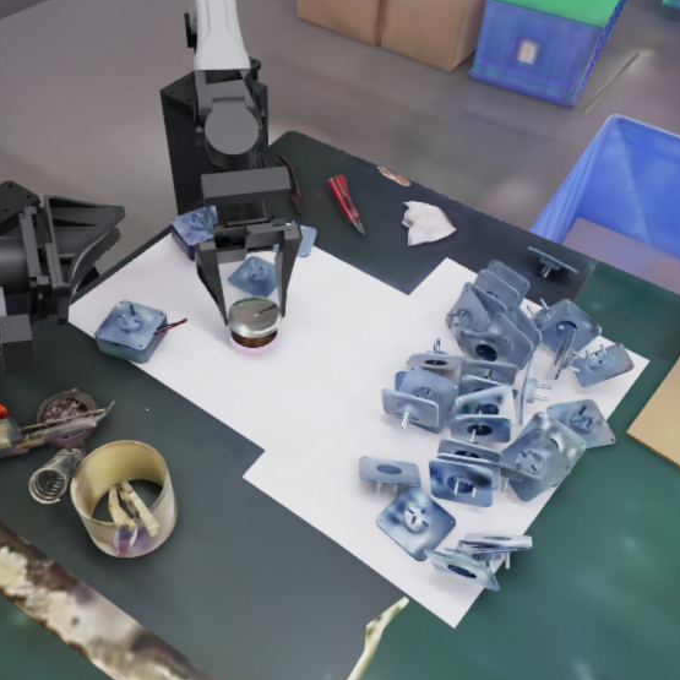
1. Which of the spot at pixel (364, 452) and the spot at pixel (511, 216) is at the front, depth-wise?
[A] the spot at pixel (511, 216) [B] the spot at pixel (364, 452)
B
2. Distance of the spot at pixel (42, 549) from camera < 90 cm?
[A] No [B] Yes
B
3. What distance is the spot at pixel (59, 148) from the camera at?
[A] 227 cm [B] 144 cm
A
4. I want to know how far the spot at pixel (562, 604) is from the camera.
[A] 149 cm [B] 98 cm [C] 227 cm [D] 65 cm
D
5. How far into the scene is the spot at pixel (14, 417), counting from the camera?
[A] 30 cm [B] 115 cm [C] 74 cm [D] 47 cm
C
